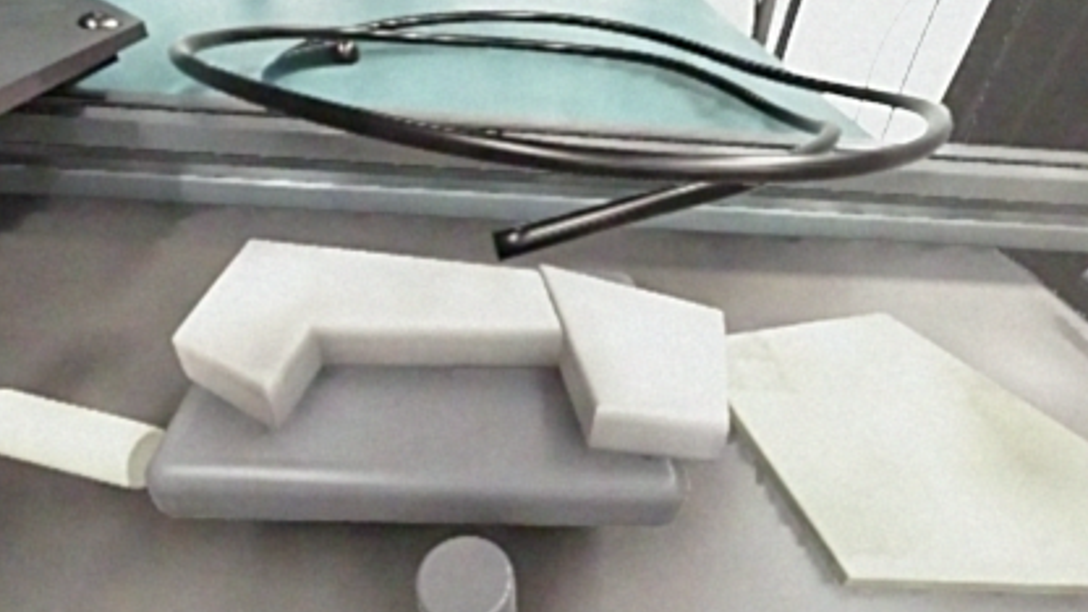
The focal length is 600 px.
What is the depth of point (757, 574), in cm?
8.0
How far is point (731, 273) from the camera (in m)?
0.139
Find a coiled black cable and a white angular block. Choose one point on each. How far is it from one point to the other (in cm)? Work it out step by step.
Coiled black cable: at (806, 160), depth ≈ 10.2 cm
White angular block: at (291, 419), depth ≈ 6.8 cm
Difference in the image plane ≈ 8.5 cm
Depth difference = 10.2 - 6.8 = 3.4 cm
Total distance = √(difference in the image plane² + depth difference²) = √(8.5² + 3.4²) = 9.2 cm
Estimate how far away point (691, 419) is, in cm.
6.3
